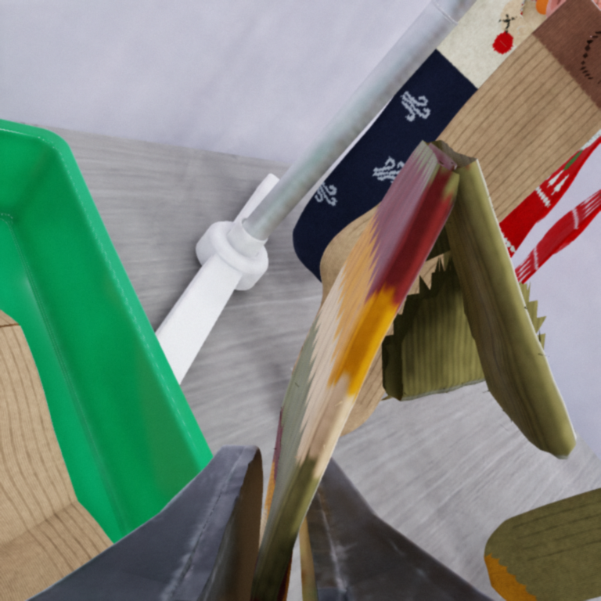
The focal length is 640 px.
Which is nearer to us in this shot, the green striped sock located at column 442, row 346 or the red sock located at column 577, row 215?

The green striped sock

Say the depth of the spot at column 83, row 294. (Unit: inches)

14.7 inches

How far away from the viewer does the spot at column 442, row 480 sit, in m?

0.544 metres

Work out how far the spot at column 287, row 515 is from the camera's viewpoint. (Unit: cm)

7.5 centimetres

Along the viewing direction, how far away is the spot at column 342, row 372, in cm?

6.9 centimetres

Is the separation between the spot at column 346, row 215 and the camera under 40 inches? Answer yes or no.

Yes

